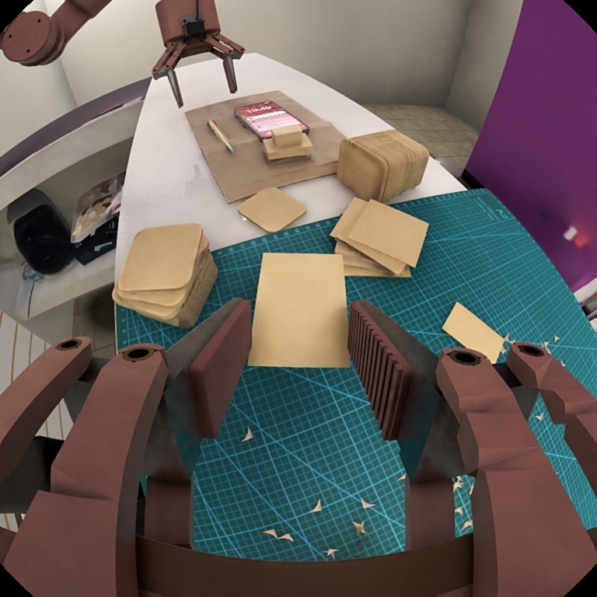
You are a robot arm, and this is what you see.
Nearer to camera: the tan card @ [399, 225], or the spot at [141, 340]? the spot at [141, 340]
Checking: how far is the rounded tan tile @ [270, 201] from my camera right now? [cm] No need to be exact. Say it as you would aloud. twenty-six centimetres
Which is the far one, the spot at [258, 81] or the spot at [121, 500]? the spot at [258, 81]
